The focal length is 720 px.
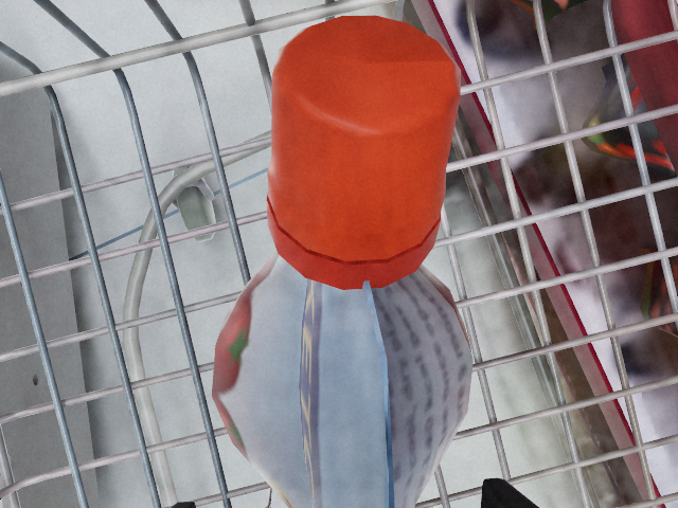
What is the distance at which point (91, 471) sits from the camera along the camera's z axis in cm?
68.4

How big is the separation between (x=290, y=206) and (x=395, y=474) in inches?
3.45

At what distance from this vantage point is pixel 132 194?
736mm

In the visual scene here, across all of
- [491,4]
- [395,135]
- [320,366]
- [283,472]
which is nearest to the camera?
[395,135]

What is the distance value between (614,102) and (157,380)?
420 millimetres

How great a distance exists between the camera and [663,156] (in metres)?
0.508

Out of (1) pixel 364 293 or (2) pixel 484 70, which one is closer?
(1) pixel 364 293

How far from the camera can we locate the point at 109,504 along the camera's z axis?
2.475 feet

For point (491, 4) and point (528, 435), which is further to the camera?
point (528, 435)

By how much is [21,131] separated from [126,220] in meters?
0.159

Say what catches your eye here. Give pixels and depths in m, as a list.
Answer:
- wire shopping cart (199, 196): 0.664 m

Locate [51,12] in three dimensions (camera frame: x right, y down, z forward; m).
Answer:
(-0.069, -0.058, 0.171)

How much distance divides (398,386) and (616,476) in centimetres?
72.4

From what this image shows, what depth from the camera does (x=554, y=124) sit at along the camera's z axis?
1.958 feet

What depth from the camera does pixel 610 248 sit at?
0.604m

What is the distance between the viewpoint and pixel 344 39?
6.2cm

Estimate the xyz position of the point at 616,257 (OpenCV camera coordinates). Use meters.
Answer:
(0.234, 0.003, 0.605)

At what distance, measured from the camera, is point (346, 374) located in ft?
0.277
